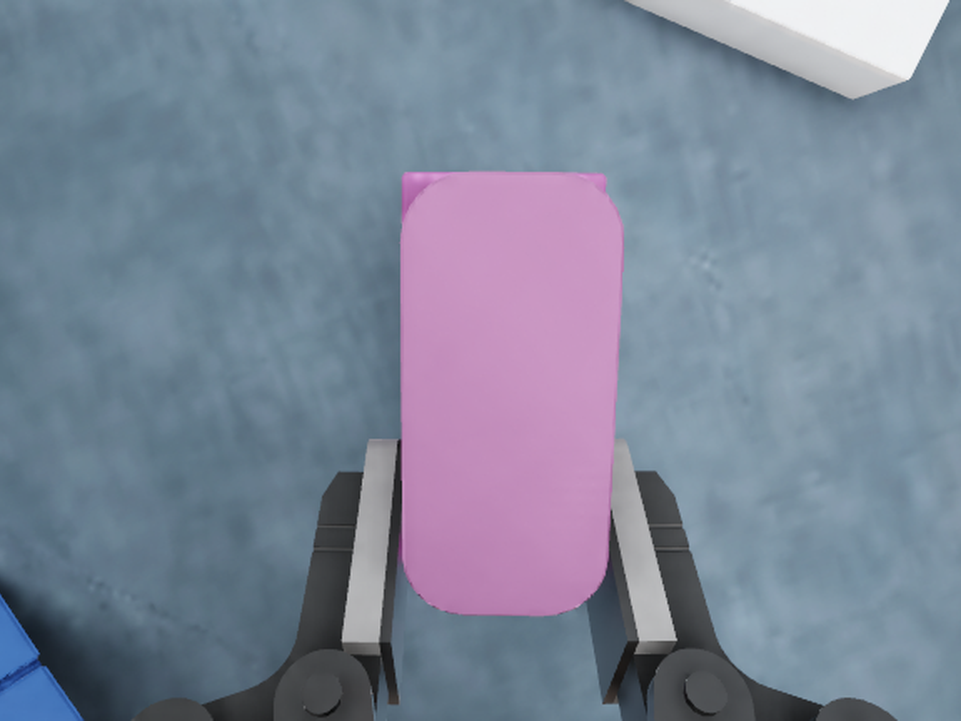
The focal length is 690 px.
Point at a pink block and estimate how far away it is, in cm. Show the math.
Pixel: (539, 381)
Opposite edges: (512, 172), (512, 615)
Span in the image = 615 - 172 = 443 px
Actual span ~ 6.0 cm
Distance from the camera = focal length * actual span / span in the image = 690 * 6.0 / 443 = 9.3 cm
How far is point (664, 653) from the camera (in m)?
0.094
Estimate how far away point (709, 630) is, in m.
0.097
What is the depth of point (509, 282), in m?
0.088
